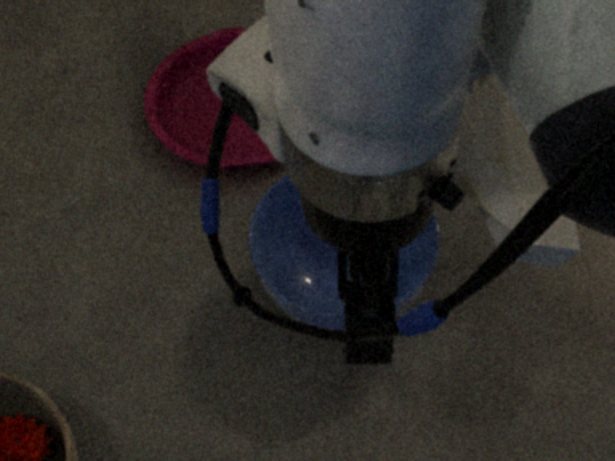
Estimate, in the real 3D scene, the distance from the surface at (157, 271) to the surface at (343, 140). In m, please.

0.435 m

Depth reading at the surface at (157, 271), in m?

0.794 m

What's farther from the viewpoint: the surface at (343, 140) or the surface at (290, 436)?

the surface at (290, 436)

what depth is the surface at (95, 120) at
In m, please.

0.892 m

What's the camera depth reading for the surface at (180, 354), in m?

0.749 m

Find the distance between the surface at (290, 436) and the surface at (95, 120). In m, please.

0.373 m

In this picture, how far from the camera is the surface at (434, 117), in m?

0.388 m

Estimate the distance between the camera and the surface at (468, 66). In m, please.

0.368 m

